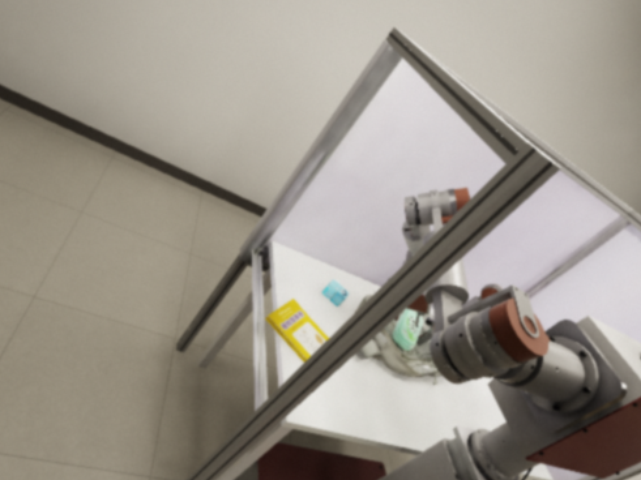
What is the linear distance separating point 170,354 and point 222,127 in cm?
147.2

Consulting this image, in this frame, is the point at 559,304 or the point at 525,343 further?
the point at 559,304

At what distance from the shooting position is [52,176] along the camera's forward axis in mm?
2133

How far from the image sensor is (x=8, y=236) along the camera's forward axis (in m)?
1.74

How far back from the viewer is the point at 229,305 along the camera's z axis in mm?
2233

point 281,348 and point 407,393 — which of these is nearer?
point 281,348

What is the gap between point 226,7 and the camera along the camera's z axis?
2207mm

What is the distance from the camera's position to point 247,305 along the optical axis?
1636 millimetres

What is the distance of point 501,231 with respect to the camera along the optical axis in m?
1.68

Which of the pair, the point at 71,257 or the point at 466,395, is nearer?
the point at 466,395

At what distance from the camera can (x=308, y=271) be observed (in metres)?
1.54

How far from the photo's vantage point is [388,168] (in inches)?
55.85

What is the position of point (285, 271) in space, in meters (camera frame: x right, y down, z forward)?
(-0.126, 0.113, 1.455)

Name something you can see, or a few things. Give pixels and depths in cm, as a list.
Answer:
- yellow paperback book (307, 342): 123.8 cm

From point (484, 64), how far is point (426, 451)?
2.32 m

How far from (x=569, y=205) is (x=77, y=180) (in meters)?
2.37

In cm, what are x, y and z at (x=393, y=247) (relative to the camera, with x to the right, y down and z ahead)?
(28.5, 2.9, 165.5)

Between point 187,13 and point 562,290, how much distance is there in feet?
7.49
